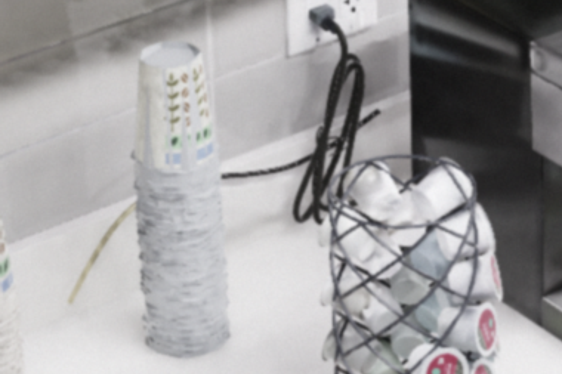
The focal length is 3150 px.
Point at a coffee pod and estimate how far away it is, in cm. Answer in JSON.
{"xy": [484, 271], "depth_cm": 299.6}
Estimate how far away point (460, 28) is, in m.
3.236
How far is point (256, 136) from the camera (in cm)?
341.0
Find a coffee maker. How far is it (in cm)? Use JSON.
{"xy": [499, 37], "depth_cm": 318.2}
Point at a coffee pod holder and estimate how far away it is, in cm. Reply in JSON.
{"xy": [410, 327], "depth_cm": 295.9}
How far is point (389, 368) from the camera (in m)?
3.097
